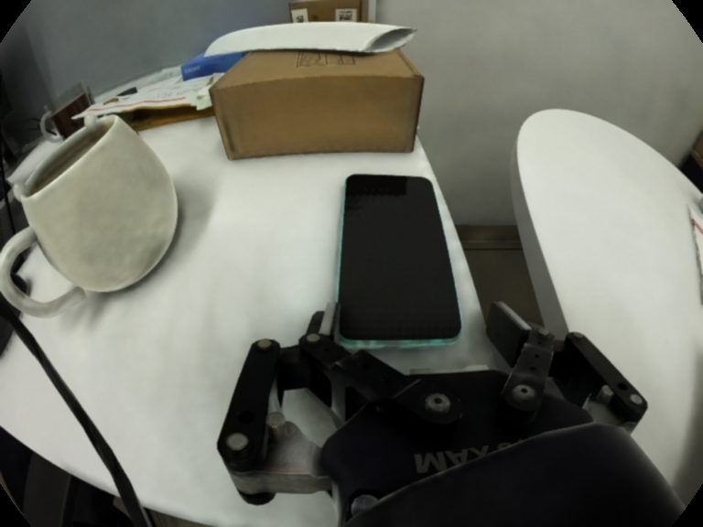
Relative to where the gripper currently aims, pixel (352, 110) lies 3.9 cm to the left and 13.6 cm up.
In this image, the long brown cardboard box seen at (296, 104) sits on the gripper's left.
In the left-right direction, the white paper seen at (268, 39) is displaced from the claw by 14.1 cm to the left.
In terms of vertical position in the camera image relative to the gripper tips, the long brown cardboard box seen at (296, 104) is further up.
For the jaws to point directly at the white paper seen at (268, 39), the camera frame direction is up.
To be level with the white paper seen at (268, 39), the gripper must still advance 16.8 cm.
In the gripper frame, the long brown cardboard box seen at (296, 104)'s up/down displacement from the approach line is 14.1 cm up.
